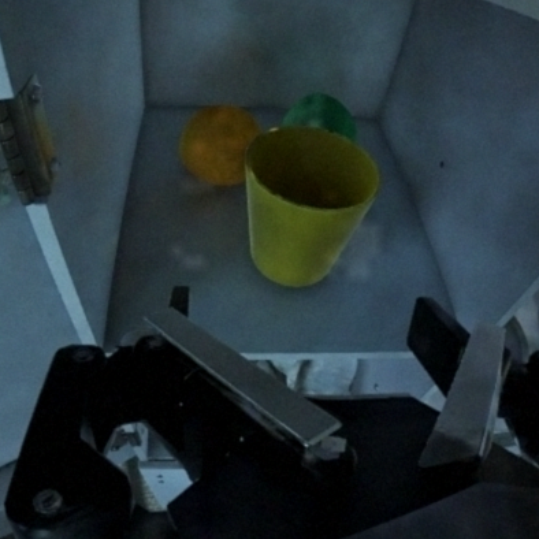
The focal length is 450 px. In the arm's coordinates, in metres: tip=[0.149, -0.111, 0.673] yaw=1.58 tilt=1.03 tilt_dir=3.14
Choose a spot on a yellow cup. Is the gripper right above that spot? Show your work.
Yellow cup: pixel (286, 207)
Going straight down, the gripper lands at: (223, 519)
Error right in the image ≈ 0.001 m
Error up in the image ≈ 0.066 m
Image right, in the arm's axes = (cos(yaw), sin(yaw)) = (cos(1.58), sin(1.58)) = (-0.009, 1.000)
Image up, in the arm's axes = (-sin(yaw), cos(yaw)) = (-1.000, -0.009)
Move = error right × image right + error up × image up = 0.001 × (-0.009, 1.000) + 0.066 × (-1.000, -0.009) = (-0.066, 0.000) m
Target = tip + move = (0.149, -0.111) + (-0.066, 0.000) = (0.083, -0.111) m
Distance to move = √((-0.066)² + 0.000²) = 0.066 m
Lined up (within 0.02 m)? 0.066 ≥ 0.02, so no
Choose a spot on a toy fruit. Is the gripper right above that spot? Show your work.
Toy fruit: pixel (218, 155)
Going straight down, the gripper lands at: (223, 519)
Error right in the image ≈ -0.034 m
Error up in the image ≈ 0.157 m
Image right, in the arm's axes = (cos(yaw), sin(yaw)) = (cos(1.58), sin(1.58)) = (-0.009, 1.000)
Image up, in the arm's axes = (-sin(yaw), cos(yaw)) = (-1.000, -0.009)
Move = error right × image right + error up × image up = -0.034 × (-0.009, 1.000) + 0.157 × (-1.000, -0.009) = (-0.157, -0.035) m
Target = tip + move = (0.149, -0.111) + (-0.157, -0.035) = (-0.008, -0.146) m
Distance to move = √((-0.157)² + (-0.035)²) = 0.161 m
Lined up (within 0.02 m)? 0.161 ≥ 0.02, so no
